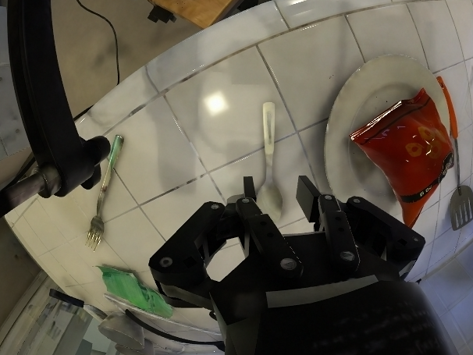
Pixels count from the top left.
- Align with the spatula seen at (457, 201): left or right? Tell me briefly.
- The spatula seen at (457, 201) lies to the gripper's right.
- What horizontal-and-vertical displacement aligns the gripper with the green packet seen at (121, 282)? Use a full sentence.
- Depth aside, aligning with the green packet seen at (121, 282) needs a move of 24.7 centimetres left and 23.7 centimetres down.
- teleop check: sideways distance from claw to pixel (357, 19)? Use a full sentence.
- The lateral move that lines the hand up with pixel (357, 19) is 10.5 centimetres right.
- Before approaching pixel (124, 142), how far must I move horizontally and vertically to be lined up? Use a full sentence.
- The sideways and vertical offset from the gripper's axis to pixel (124, 142) is 16.8 centimetres left and 2.1 centimetres up.
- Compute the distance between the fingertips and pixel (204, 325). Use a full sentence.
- The straight-line distance between the gripper tips and pixel (204, 325) is 41.2 centimetres.
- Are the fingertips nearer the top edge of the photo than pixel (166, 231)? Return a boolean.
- True.
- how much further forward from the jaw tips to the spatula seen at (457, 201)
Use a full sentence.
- Ignoring sideways offset, the spatula seen at (457, 201) is ahead of the fingertips along the gripper's pointing direction by 4.8 centimetres.
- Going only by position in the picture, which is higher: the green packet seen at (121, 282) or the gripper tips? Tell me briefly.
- In the picture, the gripper tips appear higher than the green packet seen at (121, 282).
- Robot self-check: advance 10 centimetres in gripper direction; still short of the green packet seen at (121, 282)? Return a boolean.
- False
